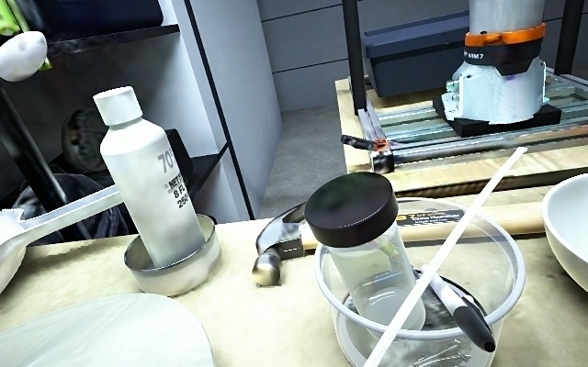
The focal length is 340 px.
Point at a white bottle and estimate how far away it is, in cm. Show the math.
Location: (158, 213)
Edge pixels: (124, 202), (181, 176)
Size in pixels = sqrt((181 - 124)**2 + (202 - 176)**2) = 63 px
Real size ~ 4.9 cm
Distance from the camera = focal length * real size / size in pixels = 340 * 4.9 / 63 = 26.4 cm
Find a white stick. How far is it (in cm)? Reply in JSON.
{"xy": [477, 204], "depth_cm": 22.7}
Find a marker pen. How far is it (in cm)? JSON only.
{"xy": [471, 319], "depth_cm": 13.5}
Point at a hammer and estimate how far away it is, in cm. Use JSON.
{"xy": [288, 228], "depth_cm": 31.9}
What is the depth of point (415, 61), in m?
0.892
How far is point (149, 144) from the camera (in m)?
0.254
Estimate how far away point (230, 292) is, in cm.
29.1
